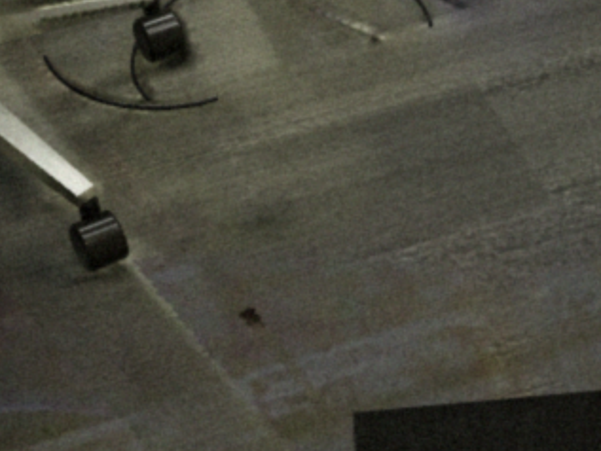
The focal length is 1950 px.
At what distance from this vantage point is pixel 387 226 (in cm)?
226.5

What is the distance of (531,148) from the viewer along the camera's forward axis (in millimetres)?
2345

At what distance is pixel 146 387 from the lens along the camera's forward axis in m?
2.11

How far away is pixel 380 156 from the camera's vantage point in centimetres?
236.5

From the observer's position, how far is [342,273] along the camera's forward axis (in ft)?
7.25

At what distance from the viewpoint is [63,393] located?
6.936ft

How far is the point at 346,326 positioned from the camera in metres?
2.14

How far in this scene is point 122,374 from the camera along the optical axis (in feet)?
6.98

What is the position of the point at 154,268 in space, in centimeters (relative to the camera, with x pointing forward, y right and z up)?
(225.5, -16.8, -4.9)

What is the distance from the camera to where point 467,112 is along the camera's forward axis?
2412mm
